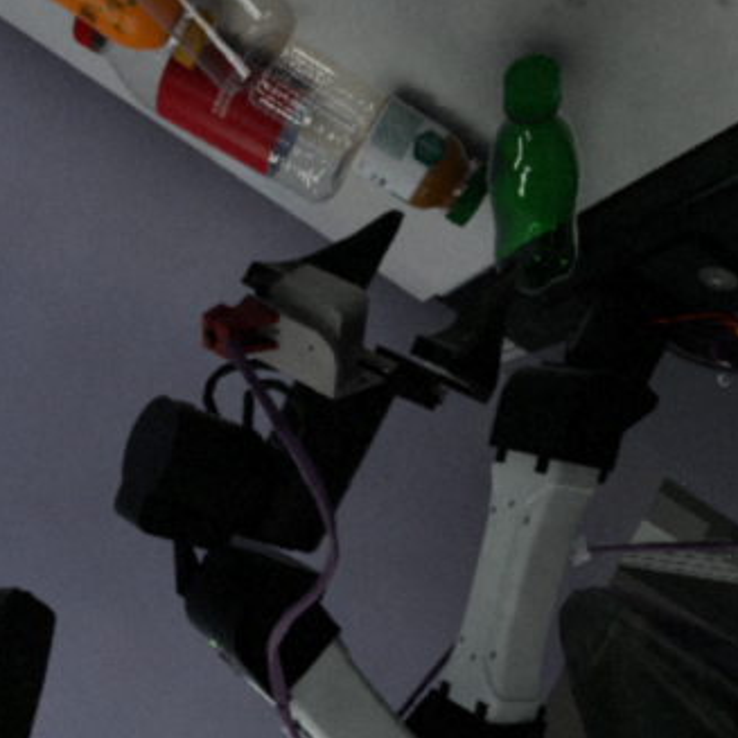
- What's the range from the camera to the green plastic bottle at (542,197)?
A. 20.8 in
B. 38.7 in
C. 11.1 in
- A
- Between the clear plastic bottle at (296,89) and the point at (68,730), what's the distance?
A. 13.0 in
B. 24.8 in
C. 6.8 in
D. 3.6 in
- B
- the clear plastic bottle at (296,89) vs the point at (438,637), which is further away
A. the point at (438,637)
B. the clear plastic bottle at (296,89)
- A
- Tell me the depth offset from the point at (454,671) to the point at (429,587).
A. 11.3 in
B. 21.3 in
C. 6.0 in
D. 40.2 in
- A
